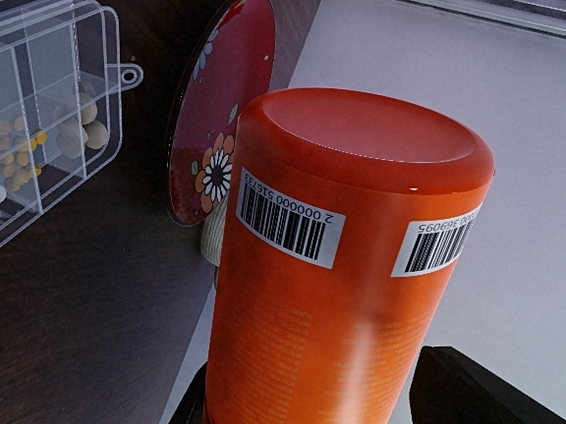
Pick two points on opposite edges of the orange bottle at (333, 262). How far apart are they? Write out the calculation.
True size ≈ 4.8 cm
Edge pixels: (221, 248), (449, 277)
Size in pixels = √((449 - 221)² + (277 - 248)²) = 230 px
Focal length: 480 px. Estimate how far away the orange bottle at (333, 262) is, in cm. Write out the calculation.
Depth = focal length · true size / size in pixels = 480 · 4.8 / 230 = 10.0 cm
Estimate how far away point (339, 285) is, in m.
0.090
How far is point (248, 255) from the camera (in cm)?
10.0
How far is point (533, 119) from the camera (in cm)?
51.8
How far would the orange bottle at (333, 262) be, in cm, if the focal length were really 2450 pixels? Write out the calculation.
Depth = focal length · true size / size in pixels = 2450 · 4.8 / 230 = 51.1 cm
